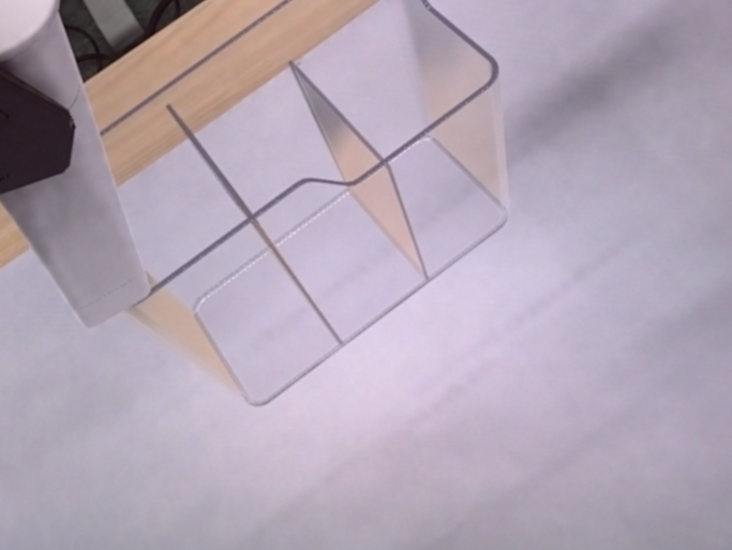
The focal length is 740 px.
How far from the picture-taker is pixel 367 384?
0.900 feet

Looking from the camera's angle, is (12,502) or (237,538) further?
(12,502)

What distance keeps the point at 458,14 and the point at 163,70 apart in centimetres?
16.5

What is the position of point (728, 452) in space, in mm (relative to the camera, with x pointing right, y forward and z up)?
(114, 236, -56)

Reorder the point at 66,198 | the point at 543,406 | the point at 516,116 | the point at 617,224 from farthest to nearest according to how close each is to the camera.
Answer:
the point at 516,116
the point at 617,224
the point at 543,406
the point at 66,198

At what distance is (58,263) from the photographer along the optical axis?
14.9cm

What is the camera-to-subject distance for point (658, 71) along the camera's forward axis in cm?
30.2

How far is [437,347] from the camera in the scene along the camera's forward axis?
274 mm

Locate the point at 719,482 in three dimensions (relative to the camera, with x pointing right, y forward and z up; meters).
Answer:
(0.110, 0.232, -0.064)

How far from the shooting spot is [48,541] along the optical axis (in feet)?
0.91

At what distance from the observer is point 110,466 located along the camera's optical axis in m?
0.28

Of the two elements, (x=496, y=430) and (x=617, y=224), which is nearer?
(x=496, y=430)

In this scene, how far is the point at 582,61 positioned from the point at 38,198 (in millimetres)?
248

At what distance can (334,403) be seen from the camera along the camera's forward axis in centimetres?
27.4

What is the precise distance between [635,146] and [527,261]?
63 millimetres

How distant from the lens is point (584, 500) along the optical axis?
240 mm

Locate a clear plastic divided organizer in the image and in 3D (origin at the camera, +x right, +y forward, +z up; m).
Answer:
(259, 153), at (-0.038, 0.267, 0.044)

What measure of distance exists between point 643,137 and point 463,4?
0.11m
